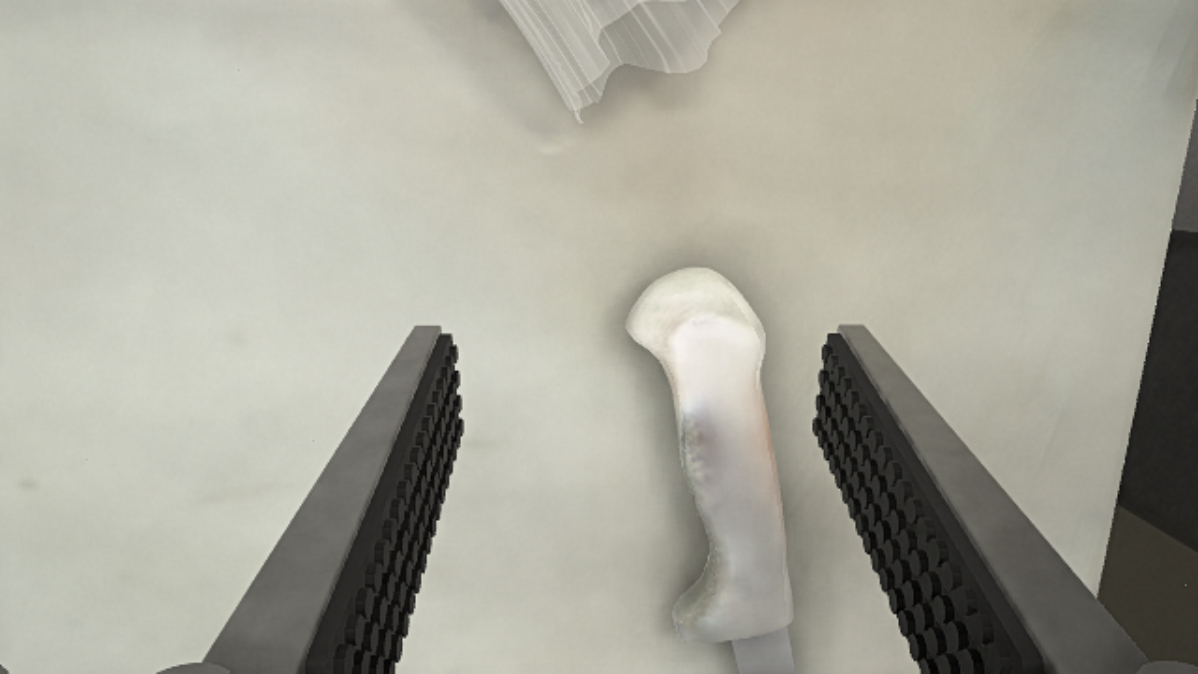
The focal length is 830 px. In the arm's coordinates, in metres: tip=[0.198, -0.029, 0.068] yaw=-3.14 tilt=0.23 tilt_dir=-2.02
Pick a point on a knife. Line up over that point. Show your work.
Knife: at (744, 573)
Where the gripper would land: (581, 269)
Error right in the image ~ 0.051 m
Error up in the image ~ -0.098 m
Image right, in the arm's axes = (cos(yaw), sin(yaw)) = (cos(-3.14), sin(-3.14)) = (-1.000, -0.002)
Image up, in the arm's axes = (-sin(yaw), cos(yaw)) = (0.002, -1.000)
Move = error right * image right + error up * image up = 0.051 * (-1.000, -0.002) + (-0.098) * (0.002, -1.000) = (-0.051, 0.098) m
Goal = tip + move = (0.198, -0.029) + (-0.051, 0.098) = (0.147, 0.069) m
Length of the move = sqrt((-0.051)**2 + 0.098**2) = 0.110 m
Lined up to begin with (within 0.02 m)? 0.110 >= 0.02, so no
